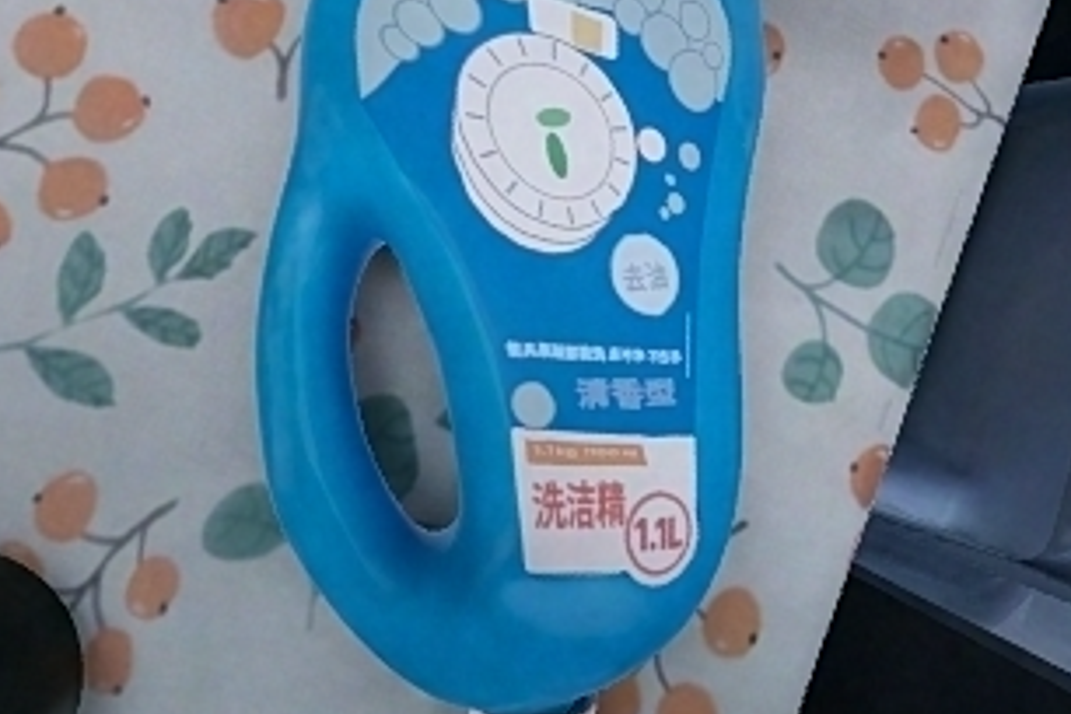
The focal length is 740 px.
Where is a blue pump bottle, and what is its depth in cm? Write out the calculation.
Location: (589, 208)
Endpoints: (262, 280), (737, 310)
Span in pixels = sqrt((737 - 262)^2 + (310 - 280)^2) = 476 px
True span: about 12.6 cm
Distance = focal length * true span / span in pixels = 740 * 12.6 / 476 = 19.6 cm
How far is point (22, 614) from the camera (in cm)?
20.3
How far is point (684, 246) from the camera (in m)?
0.194
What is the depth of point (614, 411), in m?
0.184
